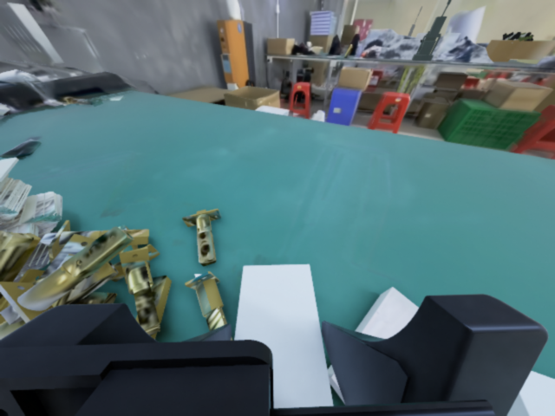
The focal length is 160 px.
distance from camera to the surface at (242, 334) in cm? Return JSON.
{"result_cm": 13.1}
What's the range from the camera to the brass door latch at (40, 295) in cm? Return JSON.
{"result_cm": 14.0}
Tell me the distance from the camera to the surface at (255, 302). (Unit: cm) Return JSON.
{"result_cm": 14.7}
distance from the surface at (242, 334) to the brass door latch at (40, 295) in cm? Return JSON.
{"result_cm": 17.9}
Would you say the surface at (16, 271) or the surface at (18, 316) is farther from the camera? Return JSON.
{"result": "surface at (16, 271)"}
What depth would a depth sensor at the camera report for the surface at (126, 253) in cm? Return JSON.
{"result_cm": 18.1}
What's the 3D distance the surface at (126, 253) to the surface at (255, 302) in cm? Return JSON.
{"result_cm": 15.6}
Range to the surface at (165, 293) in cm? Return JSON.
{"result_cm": 20.0}
